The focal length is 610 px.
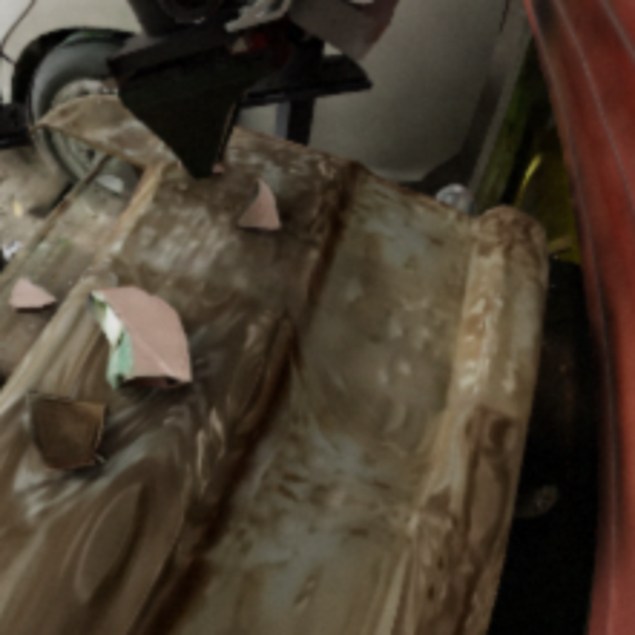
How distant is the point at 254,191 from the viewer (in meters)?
0.373

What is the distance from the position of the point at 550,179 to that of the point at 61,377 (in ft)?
3.075

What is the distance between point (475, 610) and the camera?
284 millimetres

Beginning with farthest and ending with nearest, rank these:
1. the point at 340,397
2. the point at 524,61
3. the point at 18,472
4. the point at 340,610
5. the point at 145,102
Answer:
the point at 524,61, the point at 340,397, the point at 145,102, the point at 340,610, the point at 18,472

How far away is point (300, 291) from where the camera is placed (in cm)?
35.1

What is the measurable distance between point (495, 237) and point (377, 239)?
0.285 feet

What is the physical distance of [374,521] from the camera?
313 millimetres

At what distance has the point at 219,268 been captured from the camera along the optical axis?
342mm

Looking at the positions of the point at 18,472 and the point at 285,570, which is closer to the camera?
the point at 18,472

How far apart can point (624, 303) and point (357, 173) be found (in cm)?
22.1

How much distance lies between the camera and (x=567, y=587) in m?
0.482

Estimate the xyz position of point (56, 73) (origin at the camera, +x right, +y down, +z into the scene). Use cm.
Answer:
(-64.0, -60.0, 131.7)

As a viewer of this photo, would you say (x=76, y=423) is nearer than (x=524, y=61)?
Yes

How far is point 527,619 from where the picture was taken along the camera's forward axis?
1.516 feet

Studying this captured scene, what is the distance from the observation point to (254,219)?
14.15 inches

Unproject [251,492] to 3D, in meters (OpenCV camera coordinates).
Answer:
(-0.029, 0.088, 0.297)

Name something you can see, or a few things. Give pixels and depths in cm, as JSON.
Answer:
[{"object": "brown chip", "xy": [64, 432], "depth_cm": 26.0}]

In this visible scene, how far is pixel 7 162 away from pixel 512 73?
1570 mm
